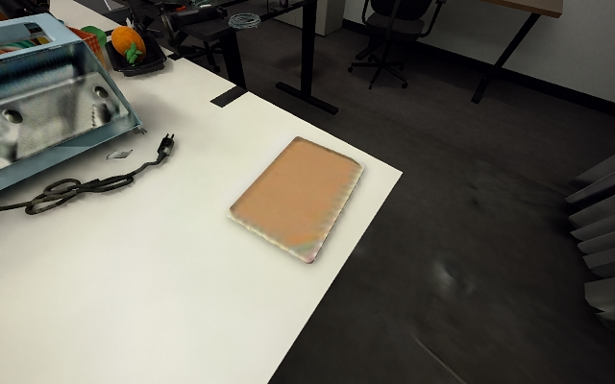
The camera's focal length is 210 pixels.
Query: Find the real distance, not the image one, between the brown cutting board at (x=307, y=210) and the large fruit plush toy at (x=123, y=40). Answer in a sentence.
Result: The segment joining the brown cutting board at (x=307, y=210) and the large fruit plush toy at (x=123, y=40) has a length of 30.2 inches.
Query: Give me the range from the camera to the large fruit plush toy at (x=123, y=40). Answer in a sentence.
Result: Along the camera's viewing axis, the large fruit plush toy at (x=123, y=40) is 25.3 inches out.
Query: Distance of the brown cutting board at (x=307, y=210) from the lens? Answer in a sentence.
Result: The brown cutting board at (x=307, y=210) sits 16.6 inches from the camera.
Query: I need the actual distance from pixel (x=98, y=37) to pixel (x=184, y=184), not the on-screen one. Answer in a sentence.
Result: In the real scene, pixel (x=98, y=37) and pixel (x=184, y=184) are separated by 29.4 inches, point to point.
Query: Compute the depth of pixel (x=367, y=354) in camera coordinates. Tell me briefly.
Result: The camera is separated from pixel (x=367, y=354) by 36.4 inches.
